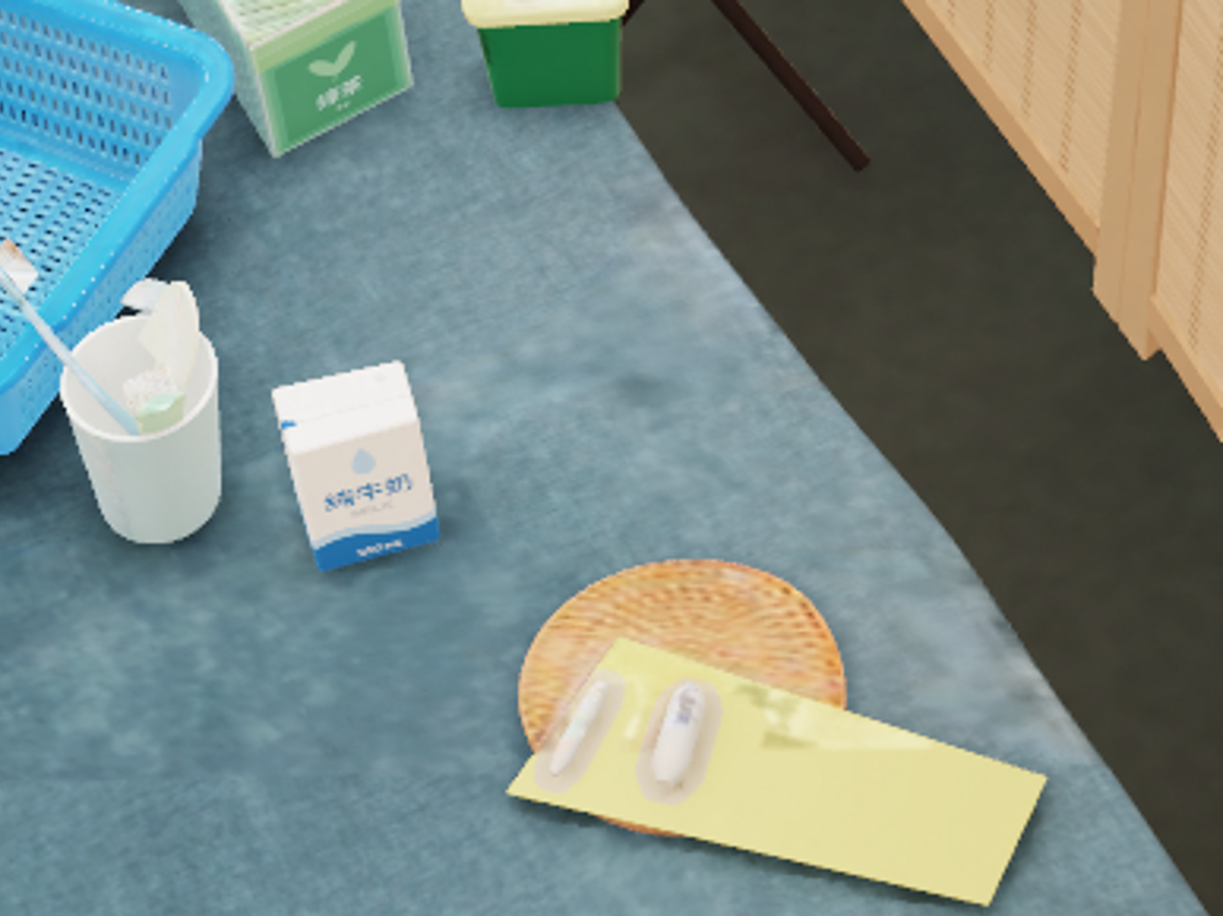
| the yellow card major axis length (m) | 0.22 |
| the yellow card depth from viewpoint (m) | 1.67 |
